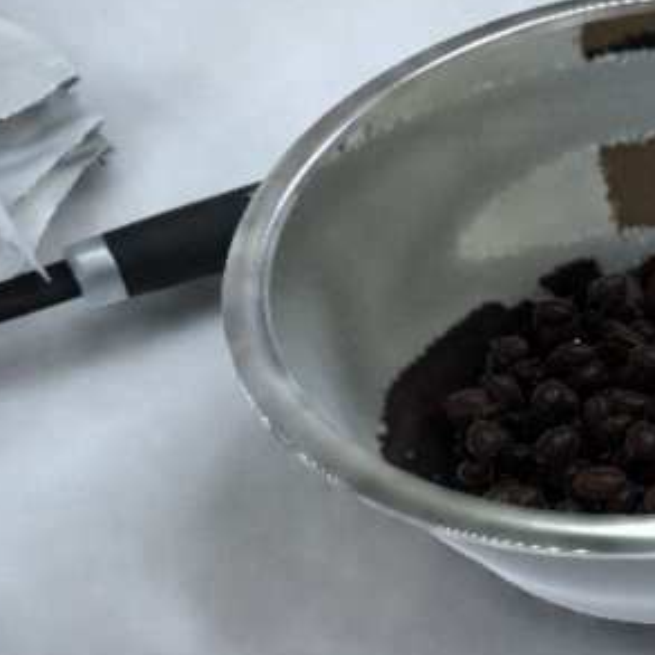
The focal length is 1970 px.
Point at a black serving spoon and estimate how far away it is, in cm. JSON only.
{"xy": [135, 262], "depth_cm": 54.6}
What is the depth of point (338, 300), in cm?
47.9
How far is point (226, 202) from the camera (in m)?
0.56
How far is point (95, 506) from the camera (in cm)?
51.2
